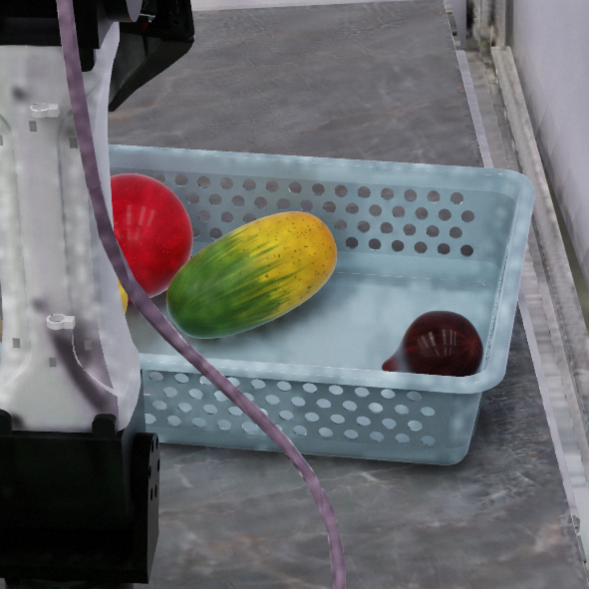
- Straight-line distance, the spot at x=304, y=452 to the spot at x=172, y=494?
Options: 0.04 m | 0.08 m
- 0.08 m
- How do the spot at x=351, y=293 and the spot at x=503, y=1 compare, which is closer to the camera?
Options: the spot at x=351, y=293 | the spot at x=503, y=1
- the spot at x=351, y=293
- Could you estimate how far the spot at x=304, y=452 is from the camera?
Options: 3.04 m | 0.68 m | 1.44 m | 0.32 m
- 1.44 m
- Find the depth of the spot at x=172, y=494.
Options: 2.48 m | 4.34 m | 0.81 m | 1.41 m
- 1.41 m
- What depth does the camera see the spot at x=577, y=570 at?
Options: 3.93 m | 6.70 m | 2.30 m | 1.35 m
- 1.35 m
